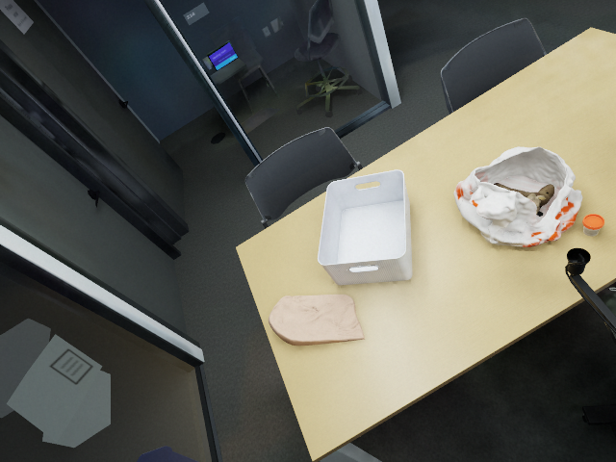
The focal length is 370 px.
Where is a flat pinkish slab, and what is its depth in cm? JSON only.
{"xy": [304, 318], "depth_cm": 128.1}
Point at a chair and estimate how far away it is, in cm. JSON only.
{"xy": [326, 160], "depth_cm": 174.1}
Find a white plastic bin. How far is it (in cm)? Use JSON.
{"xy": [379, 233], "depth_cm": 141.4}
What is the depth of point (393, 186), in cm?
141.5
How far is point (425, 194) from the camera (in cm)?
144.2
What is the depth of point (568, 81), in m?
1.508
